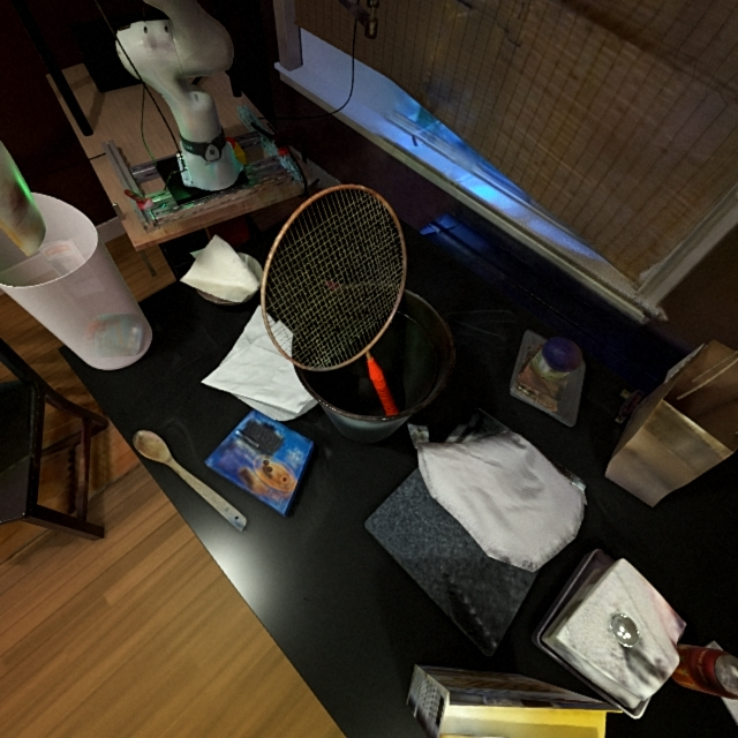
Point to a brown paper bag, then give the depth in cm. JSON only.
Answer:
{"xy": [674, 420], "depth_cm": 70.9}

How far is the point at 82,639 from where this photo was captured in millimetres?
1338

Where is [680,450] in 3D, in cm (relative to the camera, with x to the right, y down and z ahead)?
(54.4, 14.2, 73.5)

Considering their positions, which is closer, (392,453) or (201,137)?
(392,453)

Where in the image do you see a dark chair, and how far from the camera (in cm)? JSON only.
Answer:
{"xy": [19, 480], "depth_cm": 113.7}

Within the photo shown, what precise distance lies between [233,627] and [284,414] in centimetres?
89.9

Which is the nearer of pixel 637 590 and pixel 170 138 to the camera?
pixel 637 590

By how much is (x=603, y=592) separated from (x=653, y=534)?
0.224 meters

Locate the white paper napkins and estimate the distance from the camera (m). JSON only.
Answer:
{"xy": [232, 281], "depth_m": 1.073}

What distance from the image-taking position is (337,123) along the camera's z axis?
2.078 metres

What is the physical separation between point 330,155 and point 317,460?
1.919m

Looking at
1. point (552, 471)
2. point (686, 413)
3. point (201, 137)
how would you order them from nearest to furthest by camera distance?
point (552, 471) → point (686, 413) → point (201, 137)

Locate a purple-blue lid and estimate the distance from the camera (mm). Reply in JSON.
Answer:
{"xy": [564, 354], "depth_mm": 915}

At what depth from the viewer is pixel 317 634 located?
0.743 metres

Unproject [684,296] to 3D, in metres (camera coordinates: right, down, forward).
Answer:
(1.031, -0.236, 1.376)

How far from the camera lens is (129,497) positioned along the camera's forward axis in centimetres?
156.1

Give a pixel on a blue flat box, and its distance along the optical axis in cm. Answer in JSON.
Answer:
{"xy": [285, 458], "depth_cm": 85.9}

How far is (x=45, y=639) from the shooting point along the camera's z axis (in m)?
1.333

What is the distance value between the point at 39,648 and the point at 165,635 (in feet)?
1.246

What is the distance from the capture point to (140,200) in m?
1.178

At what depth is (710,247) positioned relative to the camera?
4.024 ft

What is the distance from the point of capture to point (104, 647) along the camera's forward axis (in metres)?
1.331
